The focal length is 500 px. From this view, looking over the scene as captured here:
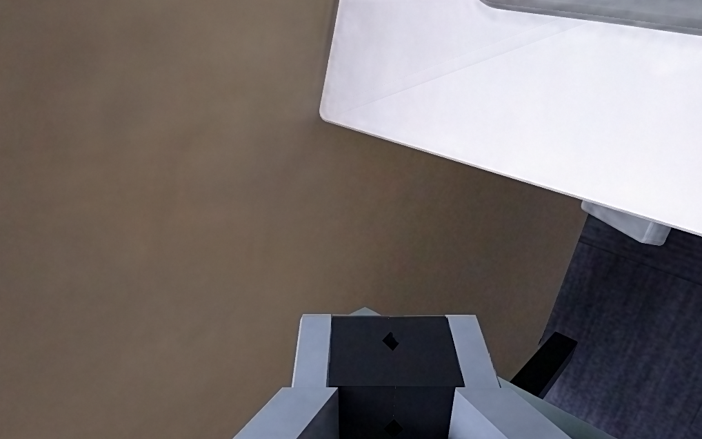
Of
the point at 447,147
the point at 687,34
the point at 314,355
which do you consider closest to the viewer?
the point at 314,355

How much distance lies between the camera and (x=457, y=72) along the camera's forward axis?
148 mm

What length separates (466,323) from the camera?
0.079 meters

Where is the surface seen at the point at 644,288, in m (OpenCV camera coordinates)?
(0.410, 0.097, 0.697)

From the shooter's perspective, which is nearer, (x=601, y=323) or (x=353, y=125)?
(x=353, y=125)

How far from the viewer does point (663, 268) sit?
68.0cm

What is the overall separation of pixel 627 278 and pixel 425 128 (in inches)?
26.49

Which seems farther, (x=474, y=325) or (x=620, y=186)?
(x=620, y=186)

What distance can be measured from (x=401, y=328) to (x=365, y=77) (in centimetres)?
11.0

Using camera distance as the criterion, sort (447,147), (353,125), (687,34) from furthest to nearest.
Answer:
(353,125)
(447,147)
(687,34)

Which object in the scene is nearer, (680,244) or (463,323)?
(463,323)

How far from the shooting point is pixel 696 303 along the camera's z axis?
66.2 cm

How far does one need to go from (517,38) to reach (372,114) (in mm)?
52

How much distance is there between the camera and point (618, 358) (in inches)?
28.74

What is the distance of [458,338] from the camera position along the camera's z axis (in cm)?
7.6

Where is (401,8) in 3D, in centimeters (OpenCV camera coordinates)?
(1.6, -6.6, 15.6)

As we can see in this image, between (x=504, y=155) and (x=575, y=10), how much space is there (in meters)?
0.040

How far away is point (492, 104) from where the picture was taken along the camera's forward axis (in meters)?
0.143

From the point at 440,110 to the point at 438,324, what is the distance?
9.0 centimetres

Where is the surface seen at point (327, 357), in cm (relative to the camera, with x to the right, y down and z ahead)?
(-0.3, 2.0, 7.3)

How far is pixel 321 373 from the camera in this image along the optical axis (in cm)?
7.0

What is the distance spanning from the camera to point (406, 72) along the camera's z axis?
158 mm
